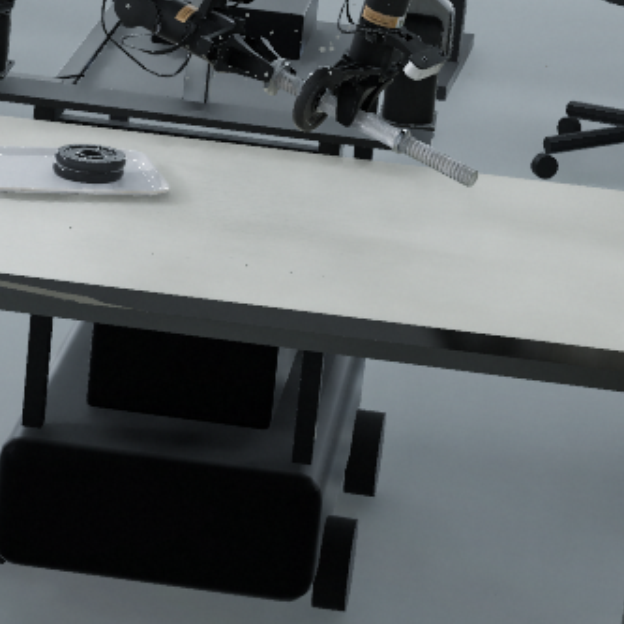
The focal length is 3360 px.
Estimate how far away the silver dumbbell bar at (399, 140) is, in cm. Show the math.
Physical span ≈ 18.7 cm
Edge pixels: (354, 118), (477, 179)
Apparent span = √((477 - 354)² + (179 - 118)²) = 137 px
Depth = focal length × physical span / apparent span = 3360 × 18.7 / 137 = 458.6 cm
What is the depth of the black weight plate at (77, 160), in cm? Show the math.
Physical span ≈ 9.0 cm
Edge pixels: (56, 158), (125, 158)
Apparent span = 125 - 56 = 69 px
Depth = focal length × physical span / apparent span = 3360 × 9.0 / 69 = 438.3 cm
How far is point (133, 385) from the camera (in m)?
5.018
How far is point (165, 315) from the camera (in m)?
4.038
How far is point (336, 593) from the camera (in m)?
4.962
